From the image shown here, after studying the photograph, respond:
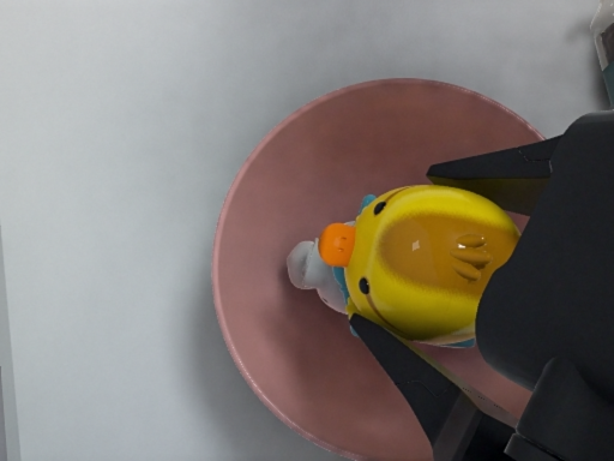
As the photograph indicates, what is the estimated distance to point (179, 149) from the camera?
0.32 m

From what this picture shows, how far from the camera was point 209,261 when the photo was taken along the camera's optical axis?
0.31 meters

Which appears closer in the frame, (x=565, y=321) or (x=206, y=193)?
(x=565, y=321)

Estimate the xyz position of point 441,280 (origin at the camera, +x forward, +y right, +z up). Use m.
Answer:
(0.174, 0.038, -0.014)

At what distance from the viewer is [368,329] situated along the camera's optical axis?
19.5 centimetres

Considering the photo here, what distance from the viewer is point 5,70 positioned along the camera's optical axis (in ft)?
1.08

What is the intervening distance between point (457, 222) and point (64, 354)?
220mm

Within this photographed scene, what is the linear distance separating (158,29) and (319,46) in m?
0.09

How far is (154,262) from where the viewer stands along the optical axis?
1.030 ft

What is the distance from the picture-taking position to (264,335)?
26.8 centimetres

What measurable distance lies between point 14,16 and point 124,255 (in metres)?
0.14

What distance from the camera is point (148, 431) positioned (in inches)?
11.92

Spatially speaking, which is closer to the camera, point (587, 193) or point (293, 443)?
point (587, 193)

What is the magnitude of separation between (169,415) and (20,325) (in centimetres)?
8.8

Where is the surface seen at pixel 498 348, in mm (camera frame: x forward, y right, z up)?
(94, 29, -18)

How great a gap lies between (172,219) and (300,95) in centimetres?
9.2

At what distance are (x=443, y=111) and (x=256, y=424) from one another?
0.17m

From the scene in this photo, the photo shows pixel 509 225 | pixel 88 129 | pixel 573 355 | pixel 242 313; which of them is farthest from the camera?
pixel 88 129

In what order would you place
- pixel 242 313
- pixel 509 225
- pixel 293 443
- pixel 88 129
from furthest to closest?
pixel 88 129, pixel 293 443, pixel 242 313, pixel 509 225

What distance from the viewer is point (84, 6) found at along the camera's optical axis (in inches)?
13.13

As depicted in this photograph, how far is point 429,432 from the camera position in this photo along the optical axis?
0.522 ft

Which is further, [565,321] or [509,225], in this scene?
[509,225]

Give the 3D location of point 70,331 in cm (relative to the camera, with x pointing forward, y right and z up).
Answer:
(31.1, -11.9, -5.1)
